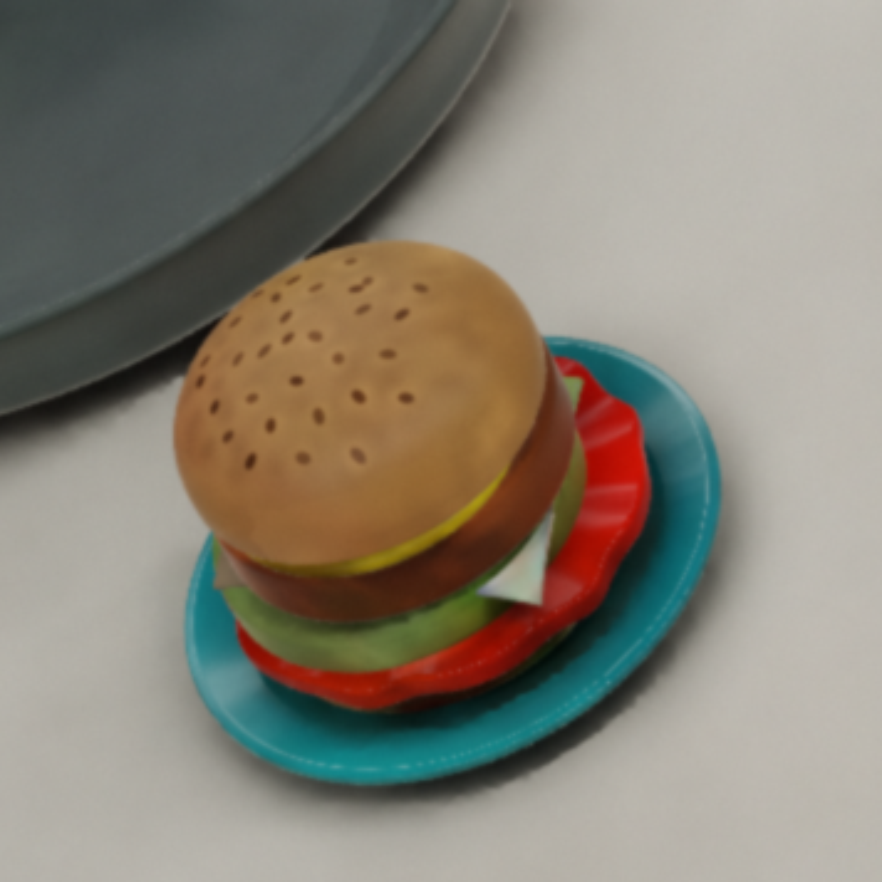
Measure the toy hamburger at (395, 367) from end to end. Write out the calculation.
Real size ~ 6.5 cm
Edges: (224, 539), (494, 270)
Size in pixels = sqrt((494 - 224)**2 + (539 - 270)**2) = 381 px
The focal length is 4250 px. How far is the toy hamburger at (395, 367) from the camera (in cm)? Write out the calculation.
Depth = focal length * real size / size in pixels = 4250 * 6.5 / 381 = 72.5 cm
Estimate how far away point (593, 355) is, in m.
0.769
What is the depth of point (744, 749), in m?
0.708
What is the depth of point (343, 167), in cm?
80.9
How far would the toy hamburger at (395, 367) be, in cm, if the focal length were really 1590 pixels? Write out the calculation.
Depth = focal length * real size / size in pixels = 1590 * 6.5 / 381 = 27.1 cm
